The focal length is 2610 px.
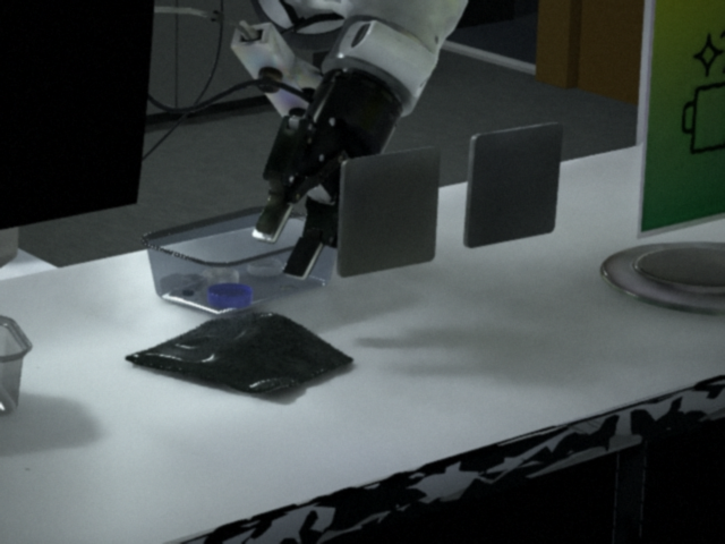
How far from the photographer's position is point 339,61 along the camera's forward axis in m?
2.229

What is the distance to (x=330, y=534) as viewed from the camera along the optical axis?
6.209ft

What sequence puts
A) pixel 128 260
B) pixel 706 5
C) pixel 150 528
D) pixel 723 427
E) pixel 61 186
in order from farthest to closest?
1. pixel 128 260
2. pixel 723 427
3. pixel 706 5
4. pixel 150 528
5. pixel 61 186

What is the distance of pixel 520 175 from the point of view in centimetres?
191.5

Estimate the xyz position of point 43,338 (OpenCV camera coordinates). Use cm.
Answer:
(-26.7, 5.6, 219.2)

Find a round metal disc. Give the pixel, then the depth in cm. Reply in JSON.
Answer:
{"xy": [676, 265], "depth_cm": 241.1}

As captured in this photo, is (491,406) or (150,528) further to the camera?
(491,406)

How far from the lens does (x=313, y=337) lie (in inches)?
85.04

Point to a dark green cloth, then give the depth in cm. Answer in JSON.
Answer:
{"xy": [283, 347], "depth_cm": 213.1}

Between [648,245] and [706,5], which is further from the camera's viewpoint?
[648,245]

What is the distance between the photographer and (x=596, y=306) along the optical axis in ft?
7.603

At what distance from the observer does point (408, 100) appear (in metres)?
2.235

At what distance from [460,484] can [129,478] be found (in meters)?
0.262

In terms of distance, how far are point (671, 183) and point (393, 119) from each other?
0.961 ft

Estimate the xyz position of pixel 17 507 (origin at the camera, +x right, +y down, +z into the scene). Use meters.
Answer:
(-0.243, 0.165, 1.839)

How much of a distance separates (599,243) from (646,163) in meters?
0.500

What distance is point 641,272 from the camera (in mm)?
2397

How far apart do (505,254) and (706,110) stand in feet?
1.488

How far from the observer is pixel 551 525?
204.0 cm
